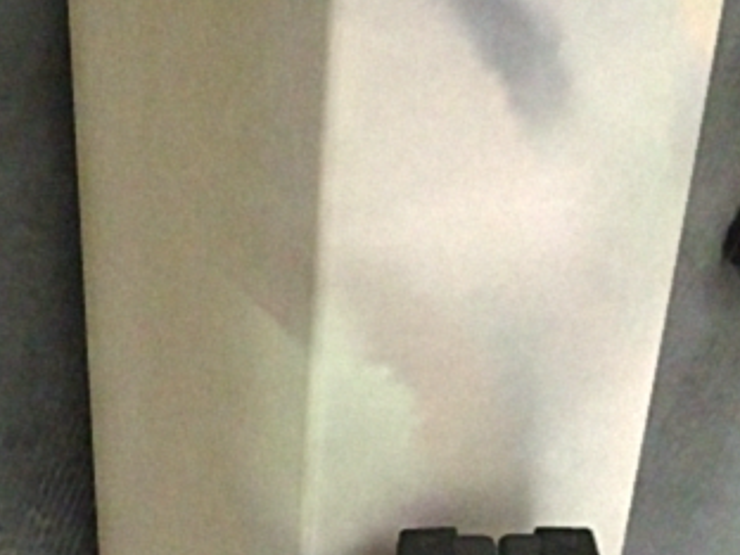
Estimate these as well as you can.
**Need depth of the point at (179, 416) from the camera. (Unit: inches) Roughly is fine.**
7 inches

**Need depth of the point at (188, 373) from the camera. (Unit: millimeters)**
159 millimeters

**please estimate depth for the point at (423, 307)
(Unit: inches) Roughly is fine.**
4 inches

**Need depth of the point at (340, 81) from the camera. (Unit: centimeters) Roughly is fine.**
10 centimeters

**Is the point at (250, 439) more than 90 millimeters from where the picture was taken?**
Yep

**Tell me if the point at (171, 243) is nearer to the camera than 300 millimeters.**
Yep

